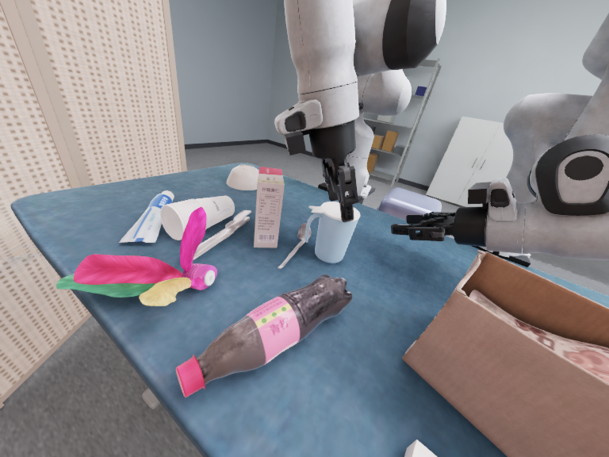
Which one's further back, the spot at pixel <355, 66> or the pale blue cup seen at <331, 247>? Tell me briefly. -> The pale blue cup seen at <331, 247> is further.
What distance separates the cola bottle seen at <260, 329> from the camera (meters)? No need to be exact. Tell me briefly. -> Its depth is about 0.24 m.
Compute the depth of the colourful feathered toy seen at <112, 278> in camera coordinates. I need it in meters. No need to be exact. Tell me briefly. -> Around 0.25 m.
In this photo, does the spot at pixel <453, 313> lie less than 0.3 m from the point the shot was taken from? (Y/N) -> Y.
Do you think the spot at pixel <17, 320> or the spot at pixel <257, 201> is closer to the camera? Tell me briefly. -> the spot at pixel <257, 201>
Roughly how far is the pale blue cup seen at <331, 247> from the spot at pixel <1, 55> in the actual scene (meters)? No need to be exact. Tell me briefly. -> They're about 1.00 m apart.
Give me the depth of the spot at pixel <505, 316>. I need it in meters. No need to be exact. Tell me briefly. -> Somewhere near 0.29 m.
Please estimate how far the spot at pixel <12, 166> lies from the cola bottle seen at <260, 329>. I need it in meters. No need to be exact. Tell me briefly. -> The distance is about 0.95 m.
